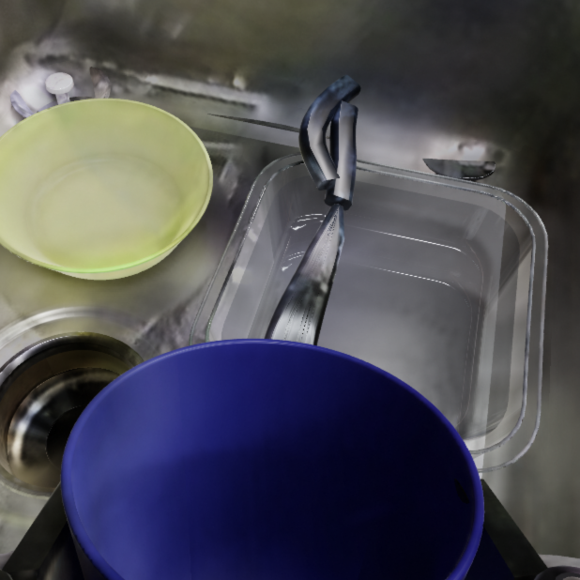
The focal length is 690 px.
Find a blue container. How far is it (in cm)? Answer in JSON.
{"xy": [330, 557], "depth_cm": 19.1}
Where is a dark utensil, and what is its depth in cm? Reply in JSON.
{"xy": [336, 170], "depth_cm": 34.0}
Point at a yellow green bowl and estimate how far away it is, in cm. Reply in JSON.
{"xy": [84, 206], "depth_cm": 40.7}
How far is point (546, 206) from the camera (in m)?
0.407
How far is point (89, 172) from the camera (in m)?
0.423
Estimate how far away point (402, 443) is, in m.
0.165
